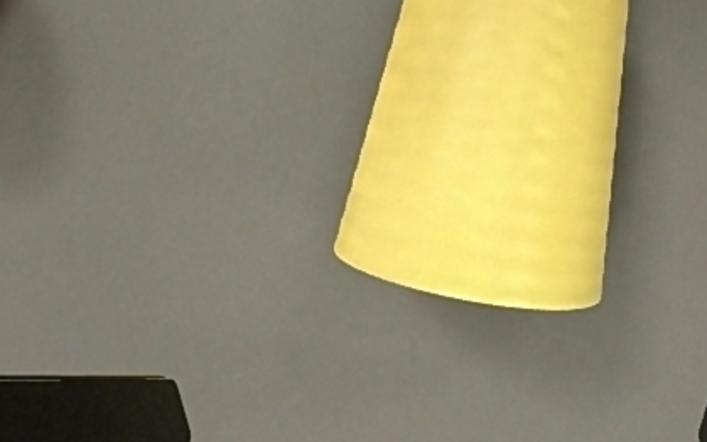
Camera-to-yellow cup at (474, 134) range? Measure in millimeters.
131
The surface at (483, 250) or the surface at (608, 388): which one is farther away from the camera?
surface at (608, 388)
How far away from the viewer does the surface at (122, 371) sit? Measure in millimeters.
273
